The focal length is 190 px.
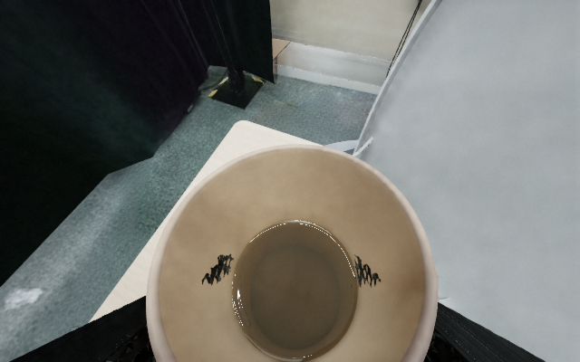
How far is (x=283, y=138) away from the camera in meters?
0.45

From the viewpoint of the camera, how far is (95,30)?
0.80 metres

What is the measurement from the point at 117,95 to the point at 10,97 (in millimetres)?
333

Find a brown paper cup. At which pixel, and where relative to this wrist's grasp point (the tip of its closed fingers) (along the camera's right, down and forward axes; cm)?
(280,303), offset (-0.6, 1.4, -1.4)

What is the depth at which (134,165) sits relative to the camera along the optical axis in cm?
122.7

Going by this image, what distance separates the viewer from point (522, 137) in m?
0.06

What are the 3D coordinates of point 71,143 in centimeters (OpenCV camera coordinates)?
(-112.9, -19.4, 95.5)

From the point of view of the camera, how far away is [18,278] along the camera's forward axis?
0.97 m

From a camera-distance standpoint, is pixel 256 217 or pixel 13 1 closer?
pixel 256 217

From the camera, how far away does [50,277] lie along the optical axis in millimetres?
958

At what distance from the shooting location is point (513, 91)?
60 millimetres

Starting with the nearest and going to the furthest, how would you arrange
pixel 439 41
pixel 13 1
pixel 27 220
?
pixel 439 41 → pixel 13 1 → pixel 27 220

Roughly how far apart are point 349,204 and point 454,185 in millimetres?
51

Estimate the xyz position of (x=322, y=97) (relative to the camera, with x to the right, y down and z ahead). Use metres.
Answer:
(0.241, -0.629, 1.389)

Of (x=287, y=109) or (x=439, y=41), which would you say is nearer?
(x=439, y=41)

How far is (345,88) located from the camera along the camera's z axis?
4.641 ft

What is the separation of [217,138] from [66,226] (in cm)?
99.1

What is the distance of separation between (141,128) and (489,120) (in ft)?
4.86
